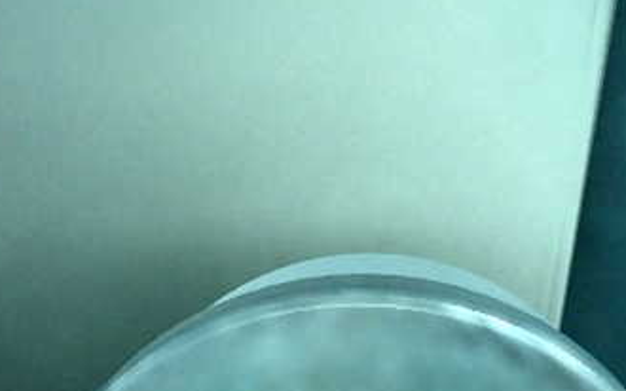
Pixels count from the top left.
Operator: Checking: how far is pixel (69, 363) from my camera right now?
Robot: 159 mm
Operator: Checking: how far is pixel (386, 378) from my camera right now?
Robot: 69 mm
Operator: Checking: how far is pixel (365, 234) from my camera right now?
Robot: 148 mm
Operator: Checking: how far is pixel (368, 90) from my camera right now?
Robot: 144 mm
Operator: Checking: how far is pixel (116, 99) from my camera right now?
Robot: 149 mm
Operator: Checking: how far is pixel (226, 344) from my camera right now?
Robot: 70 mm
